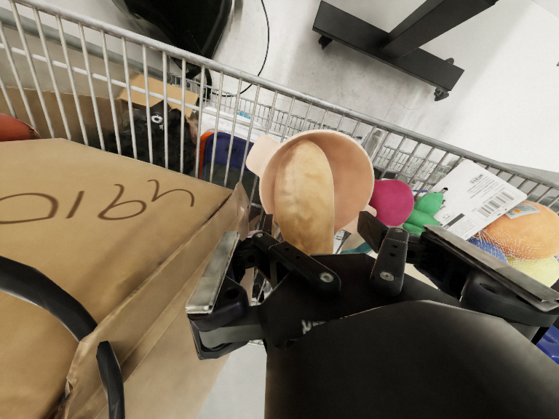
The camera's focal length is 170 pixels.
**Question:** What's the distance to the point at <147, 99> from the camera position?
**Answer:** Depth: 19.3 cm.

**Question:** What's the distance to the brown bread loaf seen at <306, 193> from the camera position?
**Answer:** Depth: 16.0 cm.

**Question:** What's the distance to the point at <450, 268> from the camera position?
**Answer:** Depth: 9.3 cm.

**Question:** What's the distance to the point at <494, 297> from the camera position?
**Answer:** Depth: 6.6 cm.

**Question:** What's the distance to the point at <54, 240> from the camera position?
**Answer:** Depth: 10.0 cm.

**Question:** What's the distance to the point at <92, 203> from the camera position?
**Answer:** Depth: 13.4 cm.

